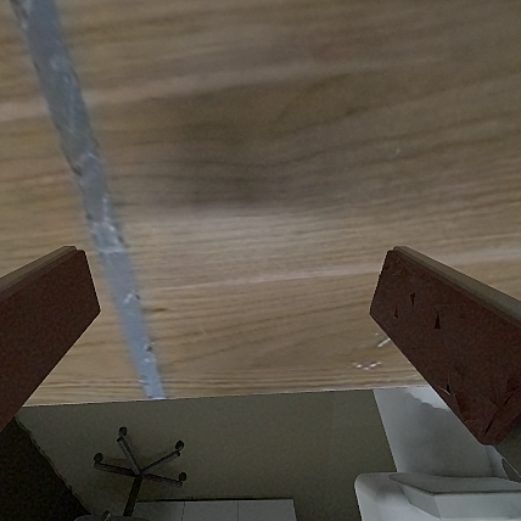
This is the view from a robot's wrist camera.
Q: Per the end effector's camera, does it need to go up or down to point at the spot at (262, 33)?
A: Up
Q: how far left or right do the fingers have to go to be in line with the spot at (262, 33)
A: 0.5 in to the right
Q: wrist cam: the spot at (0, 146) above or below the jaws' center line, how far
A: 1.5 in up
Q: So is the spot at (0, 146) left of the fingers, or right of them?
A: Left
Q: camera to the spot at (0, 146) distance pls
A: 5.6 in
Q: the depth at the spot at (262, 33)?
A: 4.7 in
